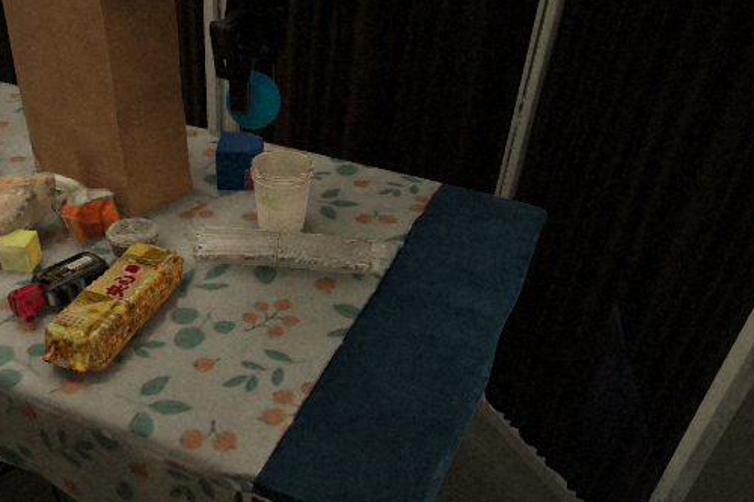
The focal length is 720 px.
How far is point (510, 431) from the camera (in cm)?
145.2
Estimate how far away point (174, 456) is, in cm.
60.1
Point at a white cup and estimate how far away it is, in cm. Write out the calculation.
Position in the image: (273, 201)
Endpoints: (254, 191), (308, 191)
Size in pixels = 308 − 254 = 54 px
Real size ≈ 6.3 cm
Depth = focal length × real size ÷ size in pixels = 720 × 6.3 ÷ 54 = 84.0 cm
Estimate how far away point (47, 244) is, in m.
0.847
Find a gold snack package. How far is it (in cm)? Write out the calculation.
Position in the image: (127, 303)
Endpoints: (88, 286), (137, 329)
Size in pixels = √((137 − 88)² + (329 − 286)²) = 65 px
Real size ≈ 6.3 cm
Depth = focal length × real size ÷ size in pixels = 720 × 6.3 ÷ 65 = 69.8 cm
